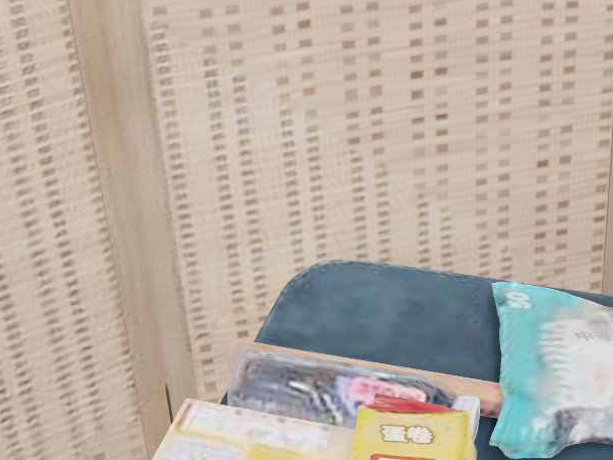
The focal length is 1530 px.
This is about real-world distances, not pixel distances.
The vector from pixel 451,264 to pixel 401,385 has a length of 0.52 m.
Looking at pixel 401,385 and pixel 451,264, what sits nearer the lens is pixel 401,385.
Pixel 8,391 sits 1.46 m from the camera.
From pixel 399,27 to pixel 8,391 it is 0.51 m.
The camera sees pixel 410,20 at a depth of 1.37 m.
Measured from the camera, pixel 474,136 is 1.45 m away.
Pixel 577,79 appears at a camera distance of 1.44 m.
